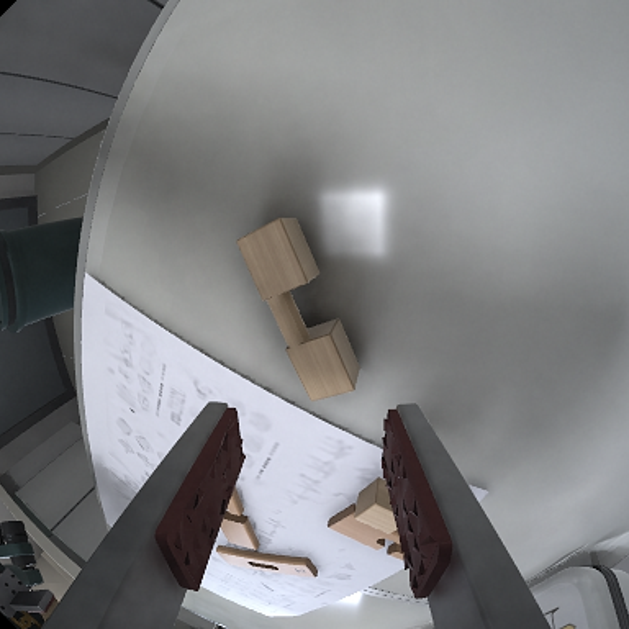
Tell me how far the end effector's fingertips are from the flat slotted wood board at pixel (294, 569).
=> 21.9 cm
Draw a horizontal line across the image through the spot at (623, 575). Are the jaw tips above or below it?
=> Above
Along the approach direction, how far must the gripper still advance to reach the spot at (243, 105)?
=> 6.2 cm
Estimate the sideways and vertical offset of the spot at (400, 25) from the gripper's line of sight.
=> Right 3.4 cm and up 14.4 cm
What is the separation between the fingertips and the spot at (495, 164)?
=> 11.5 cm
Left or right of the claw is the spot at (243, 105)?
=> Left
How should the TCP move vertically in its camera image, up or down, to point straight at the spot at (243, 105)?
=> Up
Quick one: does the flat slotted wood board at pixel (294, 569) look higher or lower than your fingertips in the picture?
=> Lower
